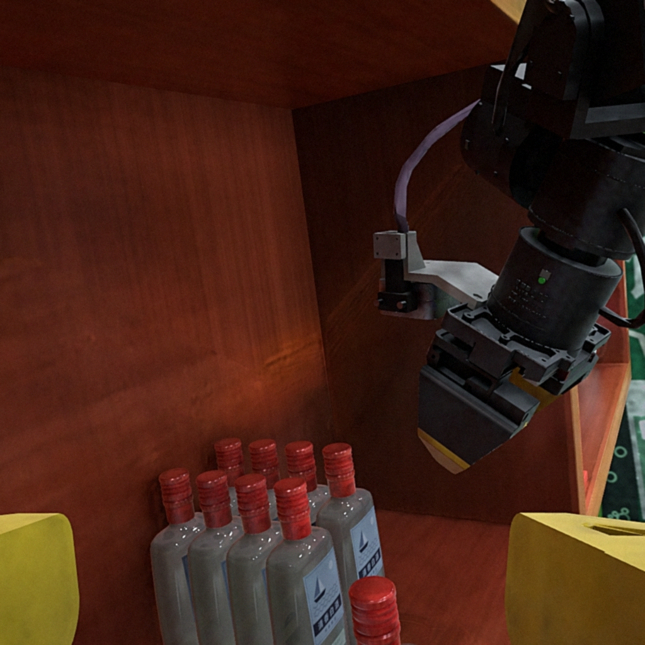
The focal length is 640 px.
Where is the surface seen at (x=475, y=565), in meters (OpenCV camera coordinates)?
(0.142, 0.225, 0.592)

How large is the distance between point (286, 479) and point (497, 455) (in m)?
0.288

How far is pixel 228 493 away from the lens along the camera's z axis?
0.469m

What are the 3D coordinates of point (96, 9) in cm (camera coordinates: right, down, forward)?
(-11.3, -15.6, 32.0)

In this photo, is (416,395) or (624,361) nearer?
(416,395)

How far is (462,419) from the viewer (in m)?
0.345

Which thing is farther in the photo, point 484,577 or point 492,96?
point 484,577

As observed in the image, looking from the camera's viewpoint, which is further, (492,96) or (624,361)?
(624,361)

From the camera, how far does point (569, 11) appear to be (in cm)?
26.0

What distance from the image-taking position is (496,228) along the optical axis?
60.2 centimetres

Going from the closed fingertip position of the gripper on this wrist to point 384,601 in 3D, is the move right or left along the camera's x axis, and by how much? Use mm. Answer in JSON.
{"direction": "right", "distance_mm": 32}

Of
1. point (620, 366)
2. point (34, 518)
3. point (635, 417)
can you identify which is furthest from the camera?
point (635, 417)

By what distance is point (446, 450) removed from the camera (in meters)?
0.356

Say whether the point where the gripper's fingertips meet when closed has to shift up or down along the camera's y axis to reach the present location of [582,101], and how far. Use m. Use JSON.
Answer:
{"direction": "up", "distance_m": 0.122}

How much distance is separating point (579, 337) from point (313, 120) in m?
0.422

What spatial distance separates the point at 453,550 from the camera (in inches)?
24.51

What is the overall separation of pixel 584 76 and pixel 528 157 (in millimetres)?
84

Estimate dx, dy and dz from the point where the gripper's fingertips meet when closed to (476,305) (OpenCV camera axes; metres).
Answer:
(0.089, -0.037, 0.283)

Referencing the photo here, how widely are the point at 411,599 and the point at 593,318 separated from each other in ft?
1.088

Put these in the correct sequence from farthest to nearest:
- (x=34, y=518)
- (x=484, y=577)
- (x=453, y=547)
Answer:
1. (x=453, y=547)
2. (x=484, y=577)
3. (x=34, y=518)

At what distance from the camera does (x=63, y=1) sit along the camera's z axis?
0.304 m

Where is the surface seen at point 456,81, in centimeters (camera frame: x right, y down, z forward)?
(12.4, -22.3, 59.2)

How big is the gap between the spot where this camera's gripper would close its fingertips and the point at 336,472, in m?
0.419

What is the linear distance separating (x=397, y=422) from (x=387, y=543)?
12.4 centimetres

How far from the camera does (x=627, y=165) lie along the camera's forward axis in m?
0.294

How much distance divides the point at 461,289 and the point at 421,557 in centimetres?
35.6

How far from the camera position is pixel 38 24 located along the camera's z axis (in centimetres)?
33.0
